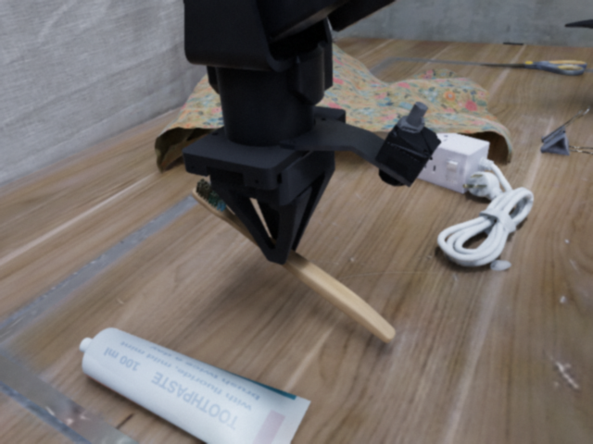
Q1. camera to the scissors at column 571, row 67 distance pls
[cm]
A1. 94.3 cm

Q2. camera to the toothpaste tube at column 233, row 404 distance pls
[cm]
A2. 30.1 cm

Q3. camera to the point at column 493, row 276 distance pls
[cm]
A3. 41.7 cm

